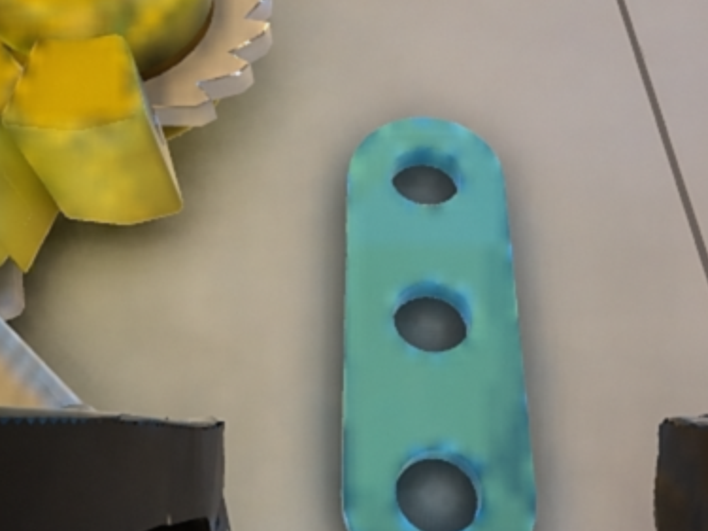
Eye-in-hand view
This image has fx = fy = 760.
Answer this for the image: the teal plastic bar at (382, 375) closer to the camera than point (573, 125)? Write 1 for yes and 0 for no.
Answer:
1
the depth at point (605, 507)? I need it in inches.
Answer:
Estimated at 5.4in.
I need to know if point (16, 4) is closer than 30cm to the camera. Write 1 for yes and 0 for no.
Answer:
1
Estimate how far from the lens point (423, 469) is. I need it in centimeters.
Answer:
14.0cm.
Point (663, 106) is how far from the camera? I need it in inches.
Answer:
I'd estimate 7.5in.
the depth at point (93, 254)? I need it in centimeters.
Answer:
Estimated at 16.3cm.
